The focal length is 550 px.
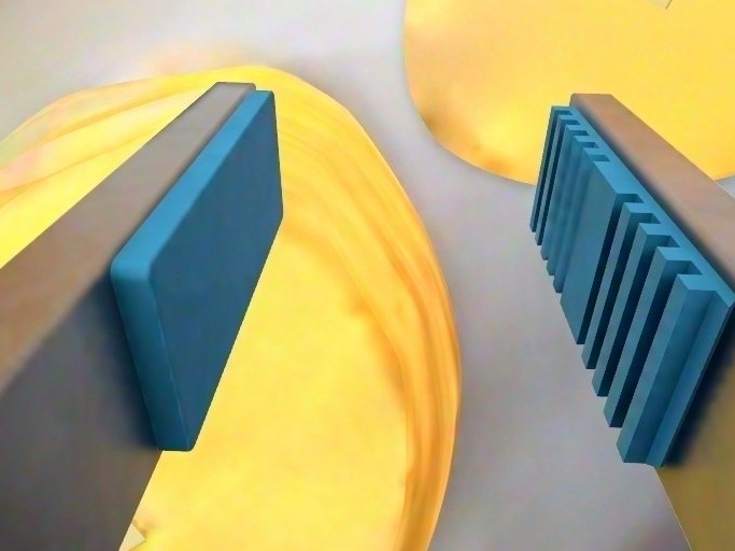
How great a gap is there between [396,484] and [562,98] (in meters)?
0.127

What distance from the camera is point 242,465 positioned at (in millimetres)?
131

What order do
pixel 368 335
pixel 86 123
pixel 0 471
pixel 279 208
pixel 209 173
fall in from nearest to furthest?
pixel 0 471 < pixel 209 173 < pixel 279 208 < pixel 368 335 < pixel 86 123

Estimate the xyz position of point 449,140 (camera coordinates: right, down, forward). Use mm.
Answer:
(27, -46, 180)

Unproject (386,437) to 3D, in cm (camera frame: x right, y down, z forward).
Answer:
(0.5, 3.7, 13.0)

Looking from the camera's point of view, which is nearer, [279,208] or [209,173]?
[209,173]

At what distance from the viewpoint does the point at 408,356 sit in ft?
0.420

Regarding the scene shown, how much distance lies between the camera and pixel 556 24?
0.167m

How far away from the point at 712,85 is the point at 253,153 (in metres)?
0.168

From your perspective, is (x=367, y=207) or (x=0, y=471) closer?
(x=0, y=471)

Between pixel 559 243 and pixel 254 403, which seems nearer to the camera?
pixel 559 243

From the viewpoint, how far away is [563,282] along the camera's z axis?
0.237 ft

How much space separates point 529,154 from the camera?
18.0 centimetres

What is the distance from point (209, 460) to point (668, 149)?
11.4cm

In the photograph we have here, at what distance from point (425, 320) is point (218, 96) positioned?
0.084 m

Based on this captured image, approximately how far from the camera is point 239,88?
0.076 metres

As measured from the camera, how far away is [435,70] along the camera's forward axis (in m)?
0.173

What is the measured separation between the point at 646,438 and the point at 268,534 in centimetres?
11.0

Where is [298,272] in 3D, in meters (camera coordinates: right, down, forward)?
(-0.015, -0.001, 0.118)

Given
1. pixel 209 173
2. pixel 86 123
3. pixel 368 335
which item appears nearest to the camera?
pixel 209 173

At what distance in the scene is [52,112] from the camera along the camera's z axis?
164mm

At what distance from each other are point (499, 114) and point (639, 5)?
0.176 feet

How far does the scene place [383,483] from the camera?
0.134 m
